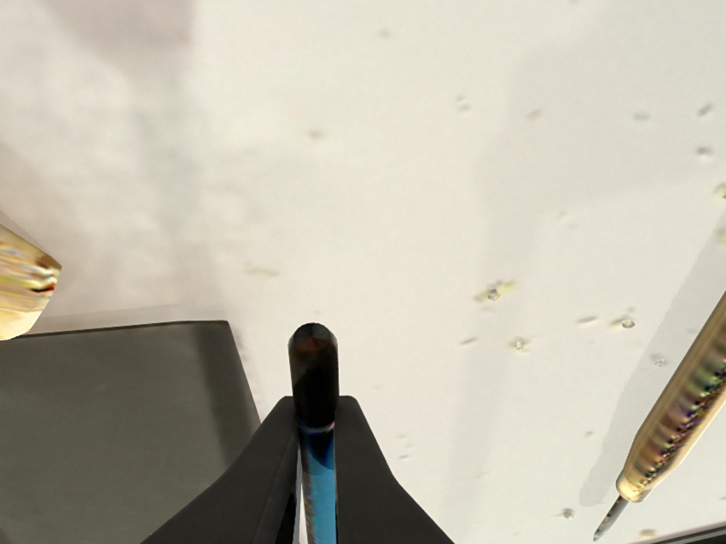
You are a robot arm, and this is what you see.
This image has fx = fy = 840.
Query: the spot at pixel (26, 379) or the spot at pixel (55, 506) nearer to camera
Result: The spot at pixel (26, 379).
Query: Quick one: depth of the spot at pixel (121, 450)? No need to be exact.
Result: ~22 cm.
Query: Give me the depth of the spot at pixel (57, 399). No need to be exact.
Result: ~21 cm.
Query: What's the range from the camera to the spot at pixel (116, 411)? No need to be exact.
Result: ~21 cm.
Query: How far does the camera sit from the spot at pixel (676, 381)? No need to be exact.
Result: ~19 cm.
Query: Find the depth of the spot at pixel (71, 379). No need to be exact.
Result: ~20 cm.
